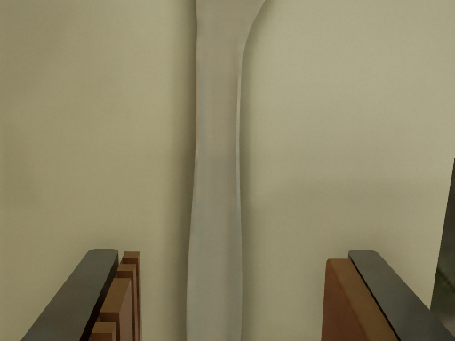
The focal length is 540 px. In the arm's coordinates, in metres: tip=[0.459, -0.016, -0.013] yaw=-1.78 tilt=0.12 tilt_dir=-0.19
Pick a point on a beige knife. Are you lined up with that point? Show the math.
Beige knife: pixel (222, 286)
Spot straight below the gripper: (227, 243)
Error right in the picture ≈ -0.001 m
Error up in the picture ≈ -0.008 m
Picture right, in the arm's axes = (cos(yaw), sin(yaw)) = (cos(-1.78), sin(-1.78)) = (-0.208, -0.978)
Picture up, in the arm's axes = (-sin(yaw), cos(yaw)) = (0.978, -0.208)
Move = error right × picture right + error up × picture up = -0.001 × (-0.208, -0.978) + (-0.008) × (0.978, -0.208) = (-0.008, 0.003) m
New position = tip + move = (0.459, -0.016) + (-0.008, 0.003) = (0.451, -0.013) m
Length of the move = √((-0.008)² + 0.003²) = 0.009 m
Lined up (within 0.02 m)? 0.009 < 0.02, so yes
